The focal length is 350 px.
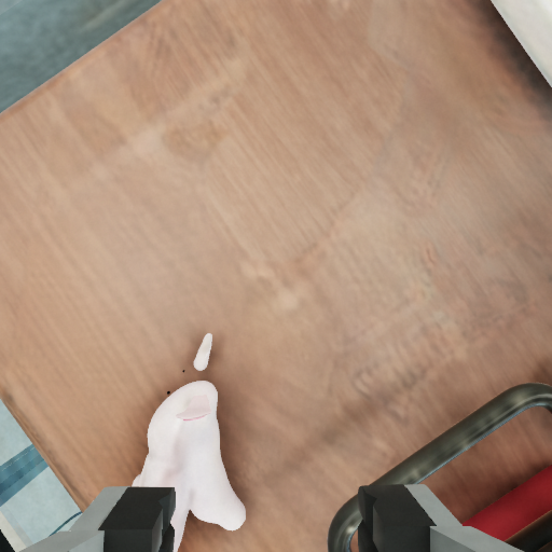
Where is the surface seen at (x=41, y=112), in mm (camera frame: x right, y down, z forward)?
(-106, -74, 156)

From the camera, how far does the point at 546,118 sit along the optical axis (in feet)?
0.527

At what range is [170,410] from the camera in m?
0.135

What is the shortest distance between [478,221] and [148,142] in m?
0.155

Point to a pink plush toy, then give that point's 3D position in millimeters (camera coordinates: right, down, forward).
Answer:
[184, 469], at (-37, 78, 139)

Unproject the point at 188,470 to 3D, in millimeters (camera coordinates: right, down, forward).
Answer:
(-36, 79, 140)

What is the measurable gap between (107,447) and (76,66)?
0.173 metres

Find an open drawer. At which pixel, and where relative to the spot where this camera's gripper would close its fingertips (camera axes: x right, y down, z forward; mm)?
(436, 451), offset (56, 4, 38)

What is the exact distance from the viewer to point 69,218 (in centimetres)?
15.6

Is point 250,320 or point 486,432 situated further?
point 250,320

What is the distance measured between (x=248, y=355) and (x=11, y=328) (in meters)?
0.107

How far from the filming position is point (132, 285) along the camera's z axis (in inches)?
6.15

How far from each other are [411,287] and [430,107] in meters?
0.083

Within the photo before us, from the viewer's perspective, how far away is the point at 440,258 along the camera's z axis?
15.9 cm

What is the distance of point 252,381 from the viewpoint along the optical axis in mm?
157

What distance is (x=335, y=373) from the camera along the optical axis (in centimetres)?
15.7

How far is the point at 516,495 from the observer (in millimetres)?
154
